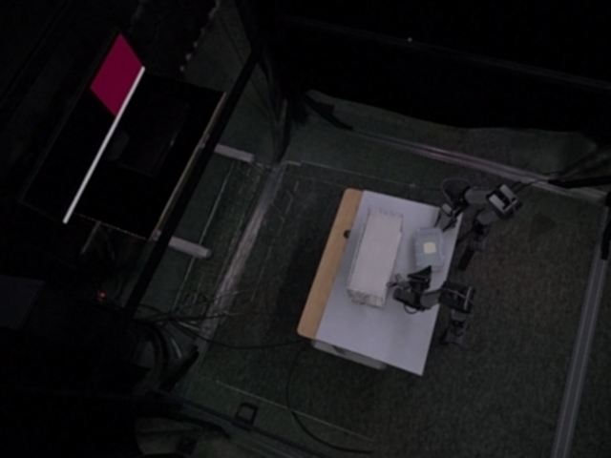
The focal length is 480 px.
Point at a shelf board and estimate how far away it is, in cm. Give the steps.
Pixel: (385, 240)
Edge pixels: (359, 249), (392, 258)
Size in pixels = sqrt((392 - 359)**2 + (258 - 249)**2) = 34 px
Real size ~ 15.2 cm
Distance from the camera = focal length * real size / size in pixels = 480 * 15.2 / 34 = 214.6 cm
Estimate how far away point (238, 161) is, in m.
3.39
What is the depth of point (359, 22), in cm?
267.2
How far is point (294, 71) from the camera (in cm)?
296.6
